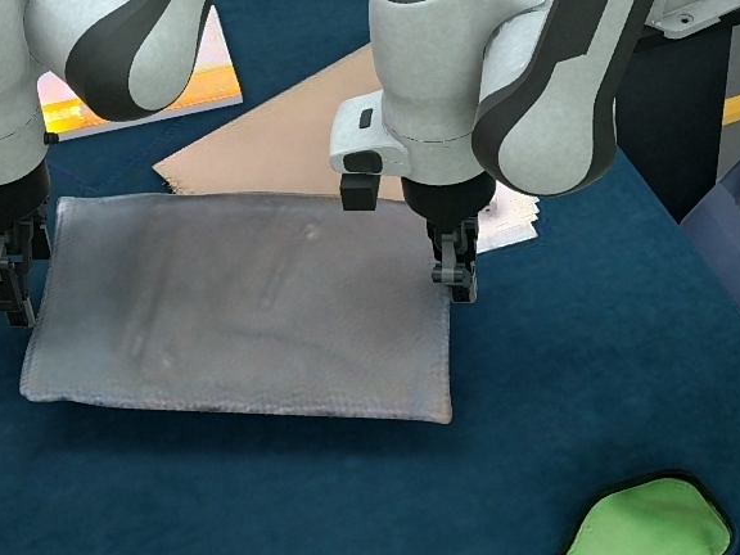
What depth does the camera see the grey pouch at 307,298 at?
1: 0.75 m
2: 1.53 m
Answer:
2
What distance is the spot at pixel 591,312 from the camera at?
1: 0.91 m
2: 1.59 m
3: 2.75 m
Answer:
2
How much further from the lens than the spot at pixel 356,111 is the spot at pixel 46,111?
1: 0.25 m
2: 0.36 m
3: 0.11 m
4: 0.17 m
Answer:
2
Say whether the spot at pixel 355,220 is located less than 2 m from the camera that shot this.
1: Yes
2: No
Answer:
1
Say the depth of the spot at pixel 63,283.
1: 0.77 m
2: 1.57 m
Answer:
2
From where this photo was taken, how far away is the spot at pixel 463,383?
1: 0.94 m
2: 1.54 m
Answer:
2
